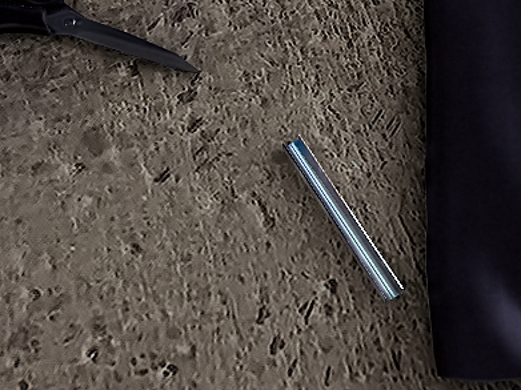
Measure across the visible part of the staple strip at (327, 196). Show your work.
Actual size ≈ 12.0 cm
Edge pixels: (291, 142), (394, 296)
Size in the image = √((394 - 291)² + (296 - 142)²) = 185 px
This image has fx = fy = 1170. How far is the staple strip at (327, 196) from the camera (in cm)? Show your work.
Distance = focal length · actual size / size in the image = 1170 · 12.0 / 185 = 75.9 cm
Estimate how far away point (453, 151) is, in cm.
73.2
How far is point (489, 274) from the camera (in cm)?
69.4
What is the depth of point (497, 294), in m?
0.687
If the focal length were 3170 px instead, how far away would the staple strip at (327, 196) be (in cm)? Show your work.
Distance = focal length · actual size / size in the image = 3170 · 12.0 / 185 = 205.6 cm
